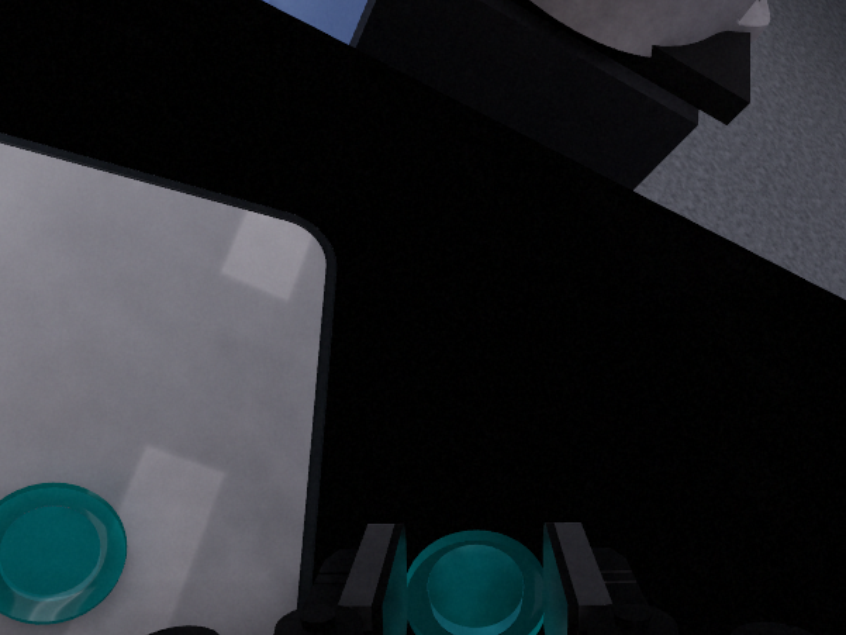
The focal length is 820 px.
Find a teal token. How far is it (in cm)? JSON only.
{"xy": [17, 548], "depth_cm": 16.2}
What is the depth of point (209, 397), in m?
0.20
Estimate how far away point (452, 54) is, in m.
0.34
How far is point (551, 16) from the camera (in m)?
0.33
